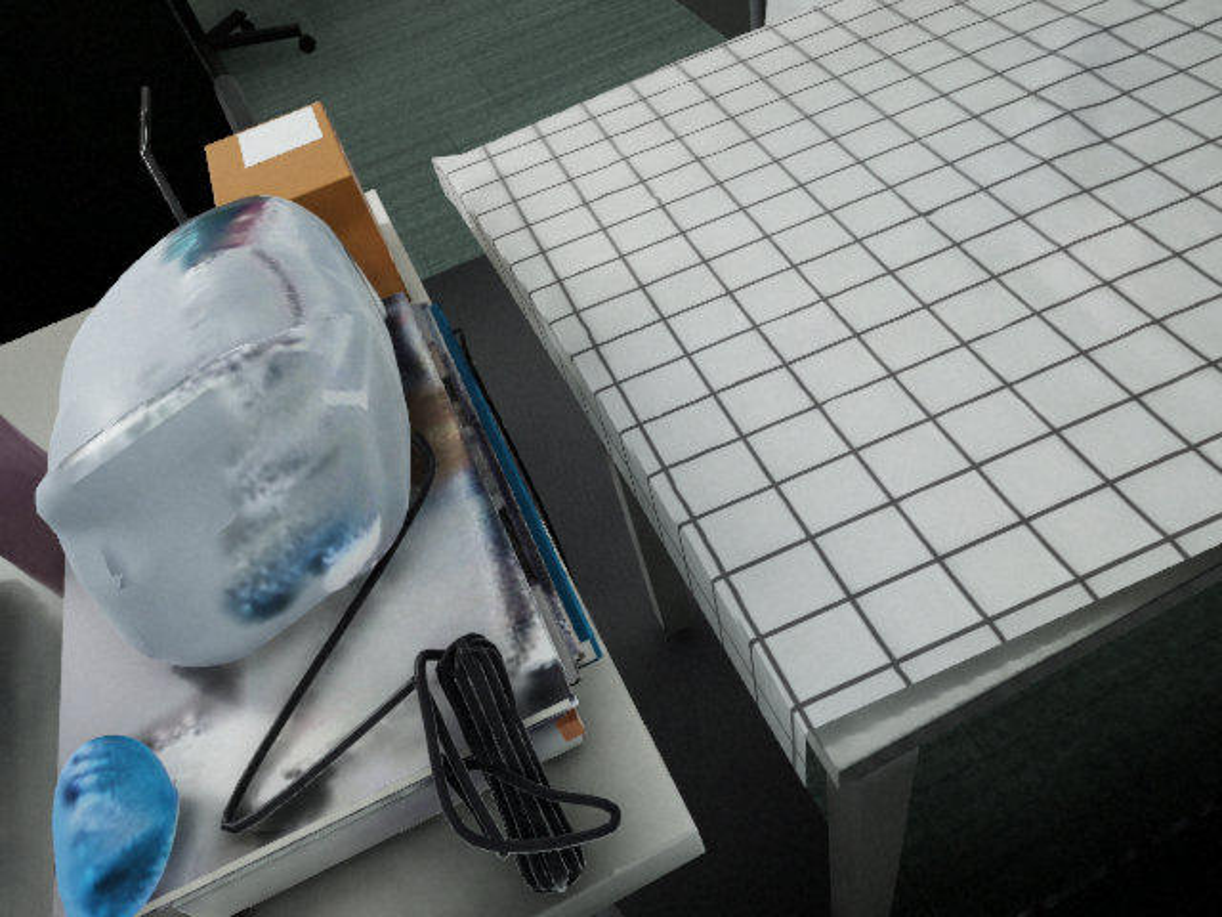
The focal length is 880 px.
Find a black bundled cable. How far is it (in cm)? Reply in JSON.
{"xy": [543, 849], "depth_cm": 31.4}
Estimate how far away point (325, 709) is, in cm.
35.9
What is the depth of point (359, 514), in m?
0.357
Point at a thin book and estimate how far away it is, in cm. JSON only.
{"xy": [449, 363], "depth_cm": 50.2}
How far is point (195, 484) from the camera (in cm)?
33.3
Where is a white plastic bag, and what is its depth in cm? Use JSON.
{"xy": [239, 518], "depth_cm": 33.4}
